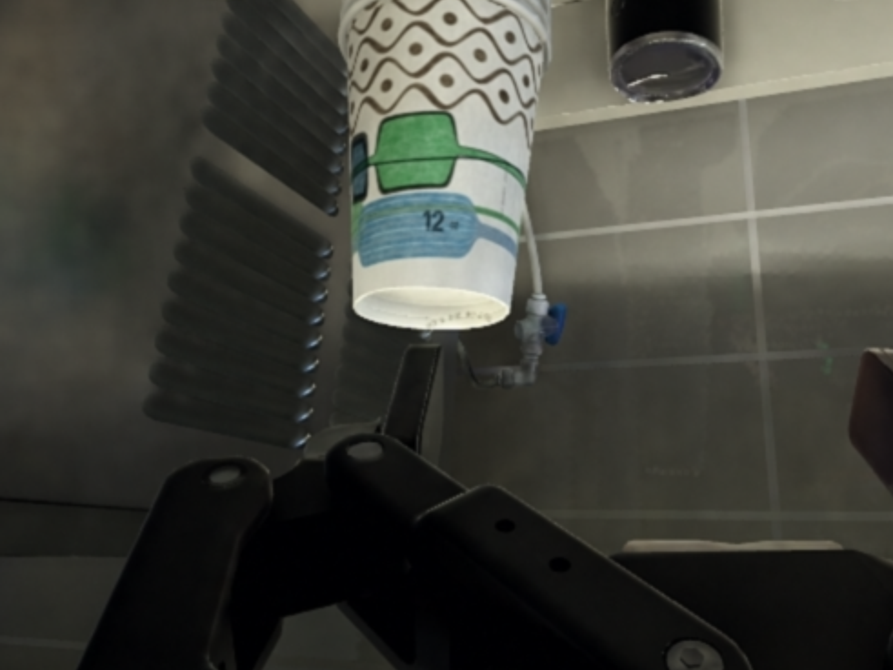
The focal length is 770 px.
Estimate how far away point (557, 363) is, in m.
0.565
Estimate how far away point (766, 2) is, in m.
0.593
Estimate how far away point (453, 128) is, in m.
0.275
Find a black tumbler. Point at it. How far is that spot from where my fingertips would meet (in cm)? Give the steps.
Where the fingertips would meet: at (637, 359), depth ≈ 17.4 cm
Black tumbler: at (659, 22), depth ≈ 52.2 cm
Ahead = object depth - fingertip depth = 52.2 - 17.4 = 34.8 cm
Right of the fingertips ≈ 5.6 cm
Down from the fingertips ≈ -18.9 cm
Straight-line distance = √(ahead² + right² + down²) = √(34.8² + 5.6² + (-18.9)²) = 40.0 cm
